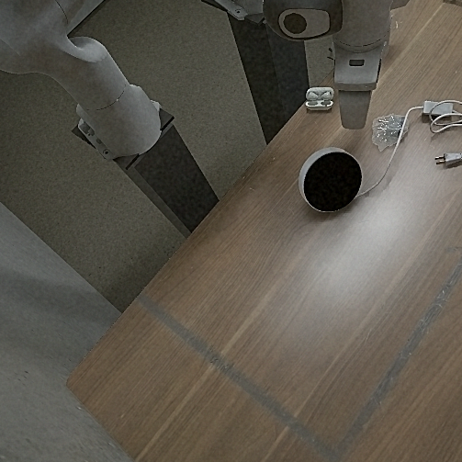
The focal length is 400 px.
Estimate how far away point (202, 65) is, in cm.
220.2
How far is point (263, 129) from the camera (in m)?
1.53
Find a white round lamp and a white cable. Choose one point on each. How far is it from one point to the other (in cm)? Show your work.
White round lamp: at (323, 191), depth ≈ 76.2 cm
White cable: at (448, 160), depth ≈ 78.9 cm
Gap in the image plane ≈ 25.7 cm
Depth gap = 78.9 - 76.2 = 2.7 cm
Straight-line distance = √(gap in the image plane² + depth gap²) = √(25.7² + 2.7²) = 25.8 cm
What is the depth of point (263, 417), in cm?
69.7
